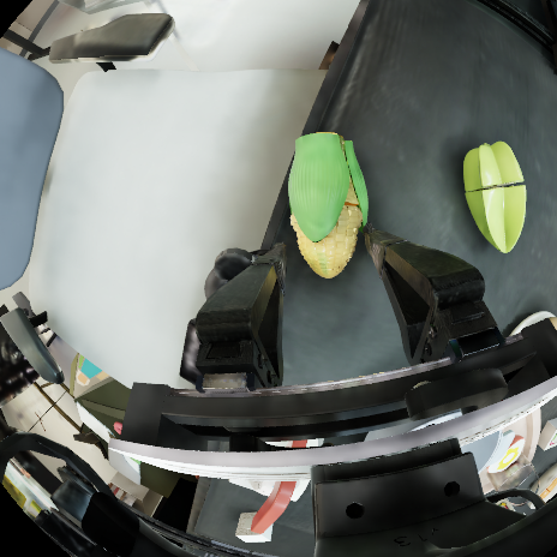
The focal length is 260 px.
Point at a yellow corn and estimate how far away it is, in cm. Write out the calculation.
Pixel: (328, 257)
Opposite edges: (299, 248), (356, 238)
Apparent size = √((356 - 299)² + (248 - 238)²) = 58 px
True size ≈ 3.2 cm
Depth = focal length × true size / apparent size = 260 × 3.2 / 58 = 14.3 cm
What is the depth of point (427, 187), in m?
0.168
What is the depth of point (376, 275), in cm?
17.6
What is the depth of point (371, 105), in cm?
16.3
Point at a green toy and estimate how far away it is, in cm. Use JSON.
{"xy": [501, 222], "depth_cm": 14.2}
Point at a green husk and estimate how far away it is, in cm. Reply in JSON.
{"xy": [318, 173], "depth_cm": 12.4}
